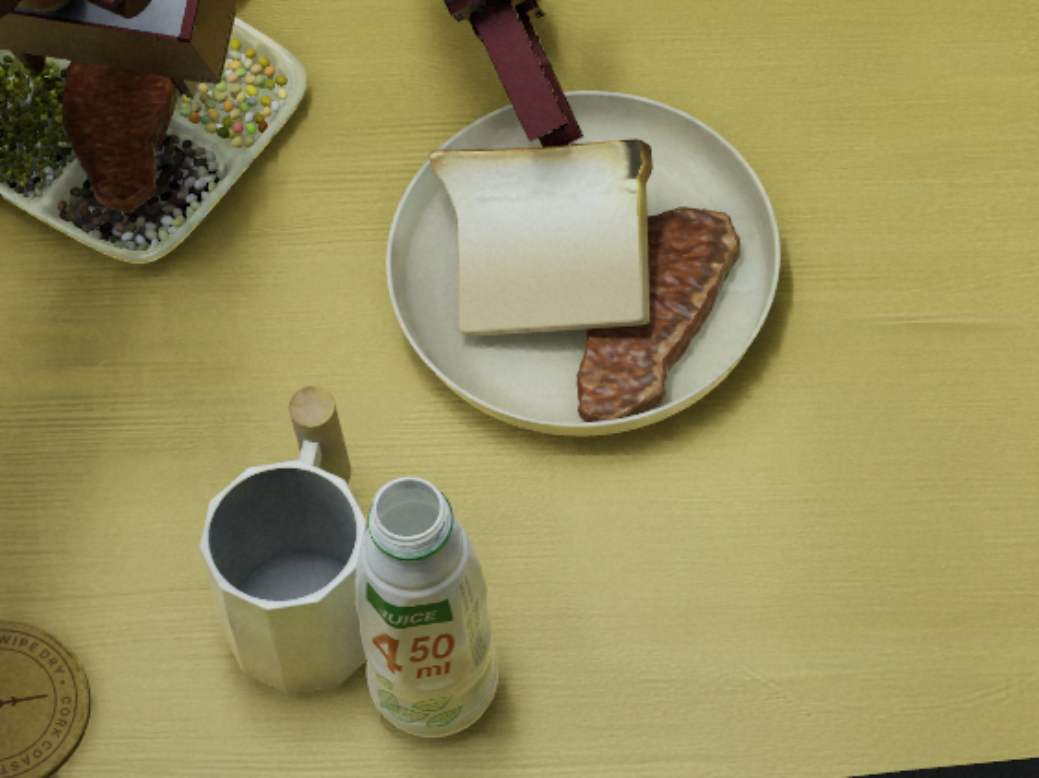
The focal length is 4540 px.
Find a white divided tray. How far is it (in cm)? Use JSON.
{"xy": [192, 131], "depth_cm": 248.7}
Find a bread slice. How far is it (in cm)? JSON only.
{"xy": [550, 257], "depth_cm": 241.2}
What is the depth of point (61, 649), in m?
2.343
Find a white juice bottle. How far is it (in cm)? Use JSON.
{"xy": [434, 563], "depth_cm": 217.9}
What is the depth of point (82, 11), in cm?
230.2
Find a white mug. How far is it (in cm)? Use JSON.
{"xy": [303, 633], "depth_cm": 227.3}
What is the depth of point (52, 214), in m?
2.461
